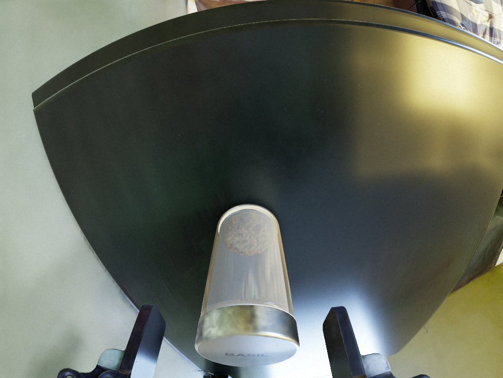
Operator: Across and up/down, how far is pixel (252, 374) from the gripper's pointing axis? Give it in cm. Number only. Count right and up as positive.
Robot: (0.7, -40.6)
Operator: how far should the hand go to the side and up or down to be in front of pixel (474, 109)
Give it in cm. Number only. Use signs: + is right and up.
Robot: (19.4, 10.8)
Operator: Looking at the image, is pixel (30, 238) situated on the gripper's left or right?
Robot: left
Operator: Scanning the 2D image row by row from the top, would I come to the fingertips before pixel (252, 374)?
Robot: yes
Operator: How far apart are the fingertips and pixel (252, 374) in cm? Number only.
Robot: 41.2
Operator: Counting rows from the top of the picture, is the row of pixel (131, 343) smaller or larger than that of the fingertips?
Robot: larger
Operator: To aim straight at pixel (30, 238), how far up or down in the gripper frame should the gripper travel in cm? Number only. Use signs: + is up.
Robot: 1.6
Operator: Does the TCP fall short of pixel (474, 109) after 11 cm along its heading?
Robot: no
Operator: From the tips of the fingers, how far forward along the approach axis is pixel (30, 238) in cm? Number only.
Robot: 1.1
